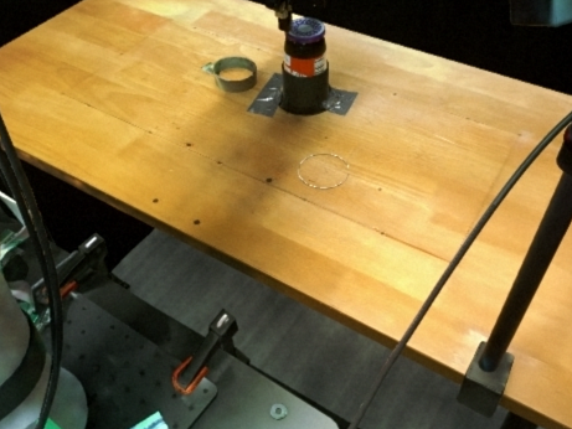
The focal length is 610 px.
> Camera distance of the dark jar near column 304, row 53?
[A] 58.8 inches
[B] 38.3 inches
[B] 38.3 inches
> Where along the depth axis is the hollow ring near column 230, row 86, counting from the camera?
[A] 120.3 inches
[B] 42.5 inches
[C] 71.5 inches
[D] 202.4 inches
[B] 42.5 inches
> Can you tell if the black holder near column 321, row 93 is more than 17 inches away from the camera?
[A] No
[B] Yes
[B] Yes
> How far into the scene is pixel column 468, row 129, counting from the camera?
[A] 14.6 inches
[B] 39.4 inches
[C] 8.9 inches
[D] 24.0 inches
[B] 39.4 inches
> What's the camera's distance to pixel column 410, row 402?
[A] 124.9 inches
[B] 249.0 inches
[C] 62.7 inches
[C] 62.7 inches
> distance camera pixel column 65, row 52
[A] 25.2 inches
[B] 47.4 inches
[B] 47.4 inches
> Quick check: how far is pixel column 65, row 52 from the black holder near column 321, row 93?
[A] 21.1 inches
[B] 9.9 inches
[A] 21.1 inches
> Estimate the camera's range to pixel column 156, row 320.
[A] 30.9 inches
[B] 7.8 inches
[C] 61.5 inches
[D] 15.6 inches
[A] 30.9 inches
